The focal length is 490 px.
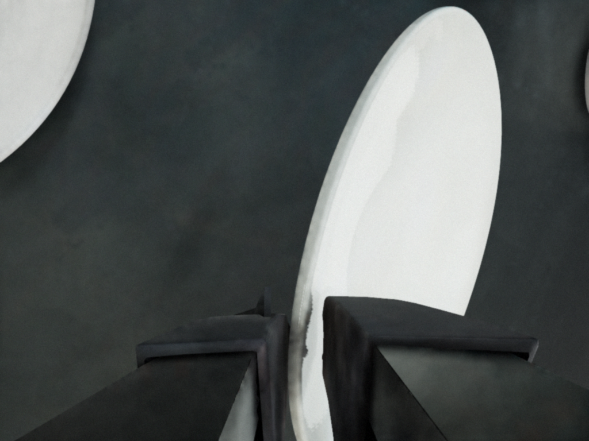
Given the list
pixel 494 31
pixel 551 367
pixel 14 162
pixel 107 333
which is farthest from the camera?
pixel 551 367

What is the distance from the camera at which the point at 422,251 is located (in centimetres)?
13.1

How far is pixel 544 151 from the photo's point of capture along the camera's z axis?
31.5cm

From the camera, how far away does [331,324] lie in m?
0.068

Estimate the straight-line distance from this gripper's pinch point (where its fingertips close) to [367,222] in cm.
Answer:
3.3

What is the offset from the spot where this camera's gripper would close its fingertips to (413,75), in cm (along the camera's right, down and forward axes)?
(1.9, -4.2, 0.8)

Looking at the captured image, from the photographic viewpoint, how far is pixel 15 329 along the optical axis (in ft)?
0.472

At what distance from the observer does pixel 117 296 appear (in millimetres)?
161

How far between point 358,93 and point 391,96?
0.128 m

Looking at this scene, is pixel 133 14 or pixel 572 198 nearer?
pixel 133 14

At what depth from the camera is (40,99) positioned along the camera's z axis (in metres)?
0.107

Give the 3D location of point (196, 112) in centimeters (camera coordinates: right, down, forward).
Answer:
(-3.3, -3.6, 16.2)

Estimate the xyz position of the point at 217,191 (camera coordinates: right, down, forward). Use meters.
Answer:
(-0.027, -0.010, 0.174)

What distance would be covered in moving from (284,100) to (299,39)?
0.075 ft

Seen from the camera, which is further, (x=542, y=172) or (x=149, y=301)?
(x=542, y=172)

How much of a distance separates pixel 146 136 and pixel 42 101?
1.89 inches

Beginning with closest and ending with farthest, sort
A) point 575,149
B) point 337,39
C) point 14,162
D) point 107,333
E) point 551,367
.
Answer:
point 14,162 → point 107,333 → point 337,39 → point 575,149 → point 551,367

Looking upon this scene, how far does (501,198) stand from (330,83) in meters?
0.156

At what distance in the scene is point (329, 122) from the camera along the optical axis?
19.8 cm

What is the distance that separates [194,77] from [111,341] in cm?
9.2

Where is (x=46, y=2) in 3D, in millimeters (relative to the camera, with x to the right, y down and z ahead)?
(-58, -51, 114)

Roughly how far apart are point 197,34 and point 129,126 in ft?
0.122

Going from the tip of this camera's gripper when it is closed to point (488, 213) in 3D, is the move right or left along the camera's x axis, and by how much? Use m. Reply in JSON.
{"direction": "right", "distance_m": 0.054}

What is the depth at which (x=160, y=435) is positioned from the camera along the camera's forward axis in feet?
0.103

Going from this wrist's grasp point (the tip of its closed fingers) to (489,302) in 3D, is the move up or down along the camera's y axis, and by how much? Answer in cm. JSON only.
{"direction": "down", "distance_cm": 3.7}

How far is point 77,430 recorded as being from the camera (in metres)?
0.032

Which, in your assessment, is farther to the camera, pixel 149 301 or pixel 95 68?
pixel 149 301
